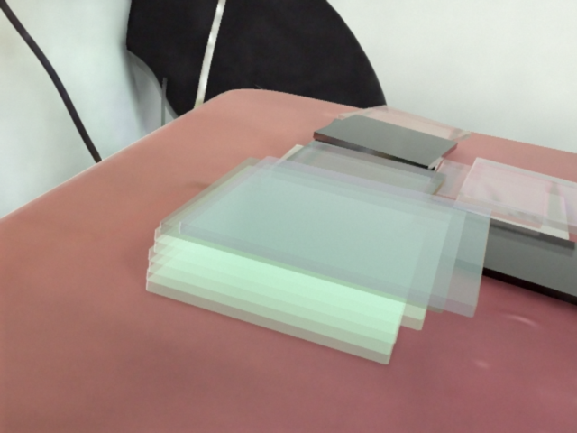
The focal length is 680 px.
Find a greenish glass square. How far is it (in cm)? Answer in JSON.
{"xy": [206, 252], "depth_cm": 17.1}
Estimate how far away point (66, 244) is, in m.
0.20
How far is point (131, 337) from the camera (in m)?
0.16
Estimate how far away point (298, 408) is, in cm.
14.6
